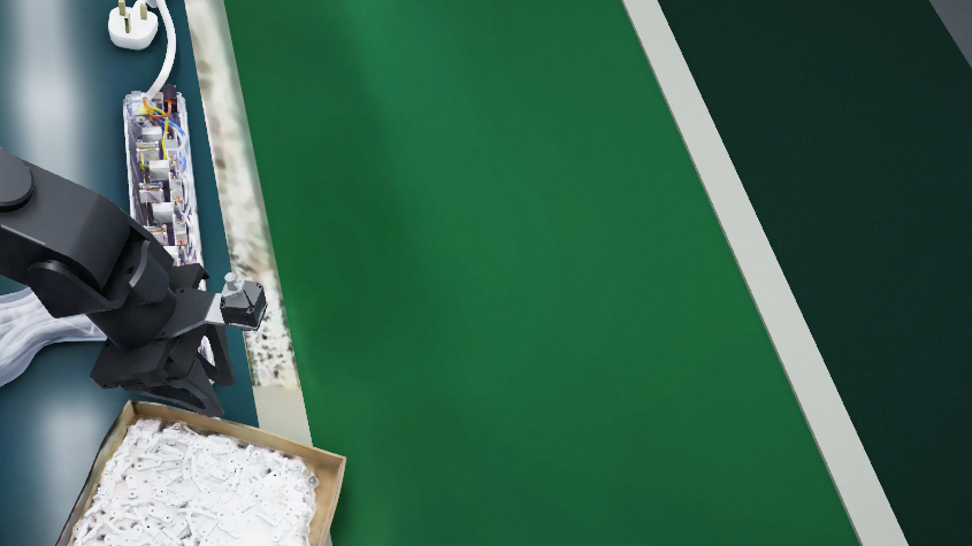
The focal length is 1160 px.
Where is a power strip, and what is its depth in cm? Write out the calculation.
Location: (174, 213)
Opposite edges: (125, 133), (188, 126)
Size in pixels = √((188 − 125)² + (133 − 126)²) = 63 px
Physical size ≈ 6.2 cm
Distance from the camera = focal length × physical size / size in pixels = 1160 × 6.2 / 63 = 114.2 cm
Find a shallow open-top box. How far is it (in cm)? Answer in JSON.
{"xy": [151, 410], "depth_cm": 95.8}
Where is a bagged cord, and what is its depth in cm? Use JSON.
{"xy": [135, 25], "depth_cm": 119.9}
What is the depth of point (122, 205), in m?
1.100
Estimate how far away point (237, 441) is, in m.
0.961
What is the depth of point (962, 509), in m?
1.047
